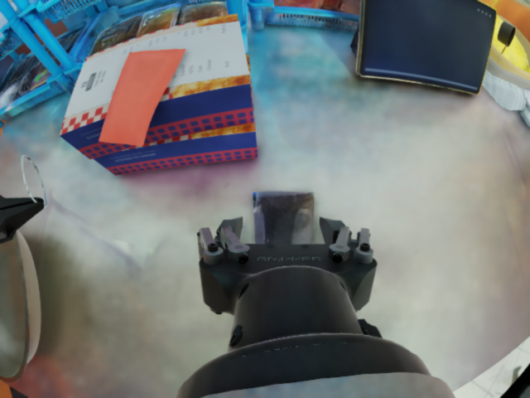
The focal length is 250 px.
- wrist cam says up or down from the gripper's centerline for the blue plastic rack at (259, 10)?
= up
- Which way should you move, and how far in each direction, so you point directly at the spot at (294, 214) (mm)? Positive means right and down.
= (+14, -2)
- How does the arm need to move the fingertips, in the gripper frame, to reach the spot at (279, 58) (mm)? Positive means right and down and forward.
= (+3, -197, +128)
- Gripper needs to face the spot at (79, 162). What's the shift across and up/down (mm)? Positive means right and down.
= (-275, -58)
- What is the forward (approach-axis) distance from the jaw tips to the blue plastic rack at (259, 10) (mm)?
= 130
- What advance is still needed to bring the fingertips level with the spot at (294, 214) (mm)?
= 6
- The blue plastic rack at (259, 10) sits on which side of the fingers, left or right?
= left
